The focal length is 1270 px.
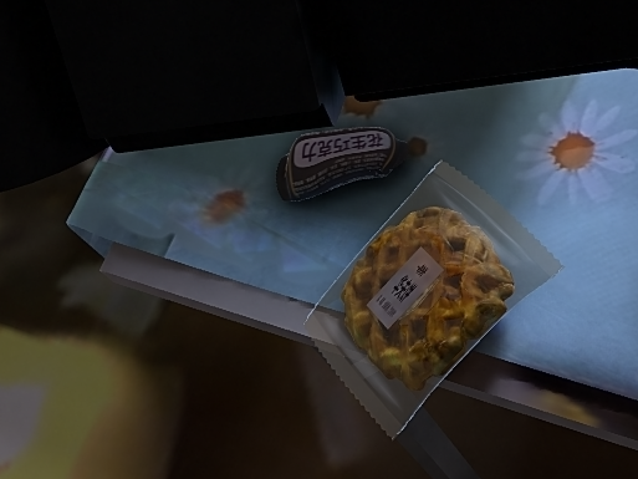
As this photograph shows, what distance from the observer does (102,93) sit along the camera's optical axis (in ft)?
1.31

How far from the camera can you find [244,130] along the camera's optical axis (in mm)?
411

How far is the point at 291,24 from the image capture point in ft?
1.24

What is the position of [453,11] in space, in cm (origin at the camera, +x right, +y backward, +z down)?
(4.1, -38.3, -6.9)

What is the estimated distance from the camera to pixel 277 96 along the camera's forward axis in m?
0.39

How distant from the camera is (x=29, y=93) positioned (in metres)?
0.41

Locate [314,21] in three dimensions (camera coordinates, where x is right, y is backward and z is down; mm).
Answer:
(-2, -394, -68)

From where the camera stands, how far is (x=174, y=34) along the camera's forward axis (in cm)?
38.5

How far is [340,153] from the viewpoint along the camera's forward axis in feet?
2.36

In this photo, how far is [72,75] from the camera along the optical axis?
0.40 m
